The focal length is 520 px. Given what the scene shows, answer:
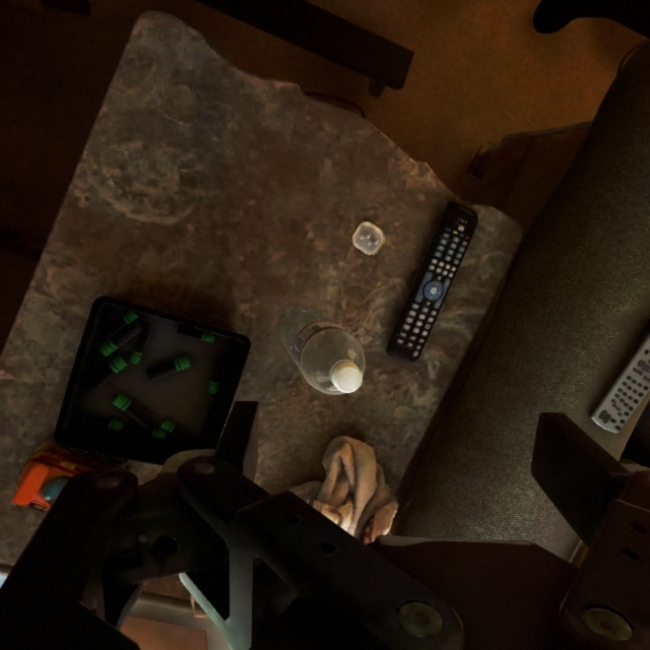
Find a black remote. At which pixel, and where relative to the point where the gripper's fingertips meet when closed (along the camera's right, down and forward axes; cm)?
(410, 329), offset (8.8, -2.5, 49.3)

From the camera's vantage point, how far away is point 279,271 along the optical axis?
0.625 meters

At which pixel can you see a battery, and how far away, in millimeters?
[180,365], 599 millimeters

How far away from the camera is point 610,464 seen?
12.7cm

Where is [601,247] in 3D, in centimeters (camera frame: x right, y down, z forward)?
(32.6, -9.2, 61.0)

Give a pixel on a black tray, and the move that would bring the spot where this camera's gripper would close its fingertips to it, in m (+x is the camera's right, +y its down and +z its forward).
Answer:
(202, 417), offset (-0.172, 0.084, 0.464)

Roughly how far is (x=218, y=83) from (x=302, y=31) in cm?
51.2

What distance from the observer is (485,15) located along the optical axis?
3.925ft

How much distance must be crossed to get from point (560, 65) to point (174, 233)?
1148mm

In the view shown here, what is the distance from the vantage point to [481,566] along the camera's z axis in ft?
0.292

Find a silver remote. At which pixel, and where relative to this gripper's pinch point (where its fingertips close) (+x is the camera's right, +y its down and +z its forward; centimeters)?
(611, 405), offset (31.2, 6.3, 43.1)

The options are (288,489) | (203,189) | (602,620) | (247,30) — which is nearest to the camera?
(602,620)

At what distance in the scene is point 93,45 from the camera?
101.0cm

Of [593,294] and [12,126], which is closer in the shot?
[593,294]

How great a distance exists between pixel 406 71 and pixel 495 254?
54.3 cm

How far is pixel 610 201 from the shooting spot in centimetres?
61.2

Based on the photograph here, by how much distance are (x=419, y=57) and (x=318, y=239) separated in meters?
0.780

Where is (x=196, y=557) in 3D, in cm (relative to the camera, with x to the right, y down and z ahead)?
(-2.7, 4.9, 10.9)

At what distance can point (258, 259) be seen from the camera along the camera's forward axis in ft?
2.019

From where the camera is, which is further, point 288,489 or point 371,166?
point 288,489

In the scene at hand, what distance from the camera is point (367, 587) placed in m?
0.073
